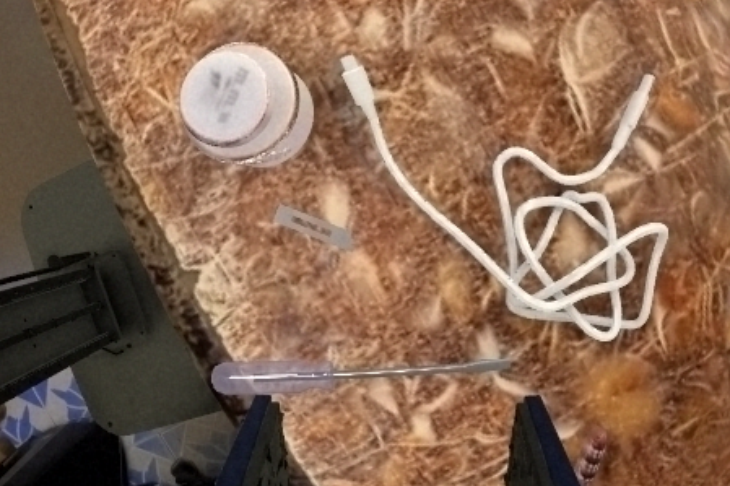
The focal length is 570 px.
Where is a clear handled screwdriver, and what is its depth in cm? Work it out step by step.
Pixel: (265, 381)
Opposite edges: (211, 379), (498, 369)
Span in the image = sqrt((498 - 211)^2 + (379 - 369)^2) = 287 px
True span: about 14.2 cm
Depth = focal length * true span / span in the image = 570 * 14.2 / 287 = 28.2 cm
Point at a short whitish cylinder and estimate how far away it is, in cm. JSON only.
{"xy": [233, 101], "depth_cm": 21.6}
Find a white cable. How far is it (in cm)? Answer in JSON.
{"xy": [360, 93], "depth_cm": 25.1}
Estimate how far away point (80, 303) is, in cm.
88.2
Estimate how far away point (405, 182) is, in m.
0.268
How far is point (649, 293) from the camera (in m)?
0.254
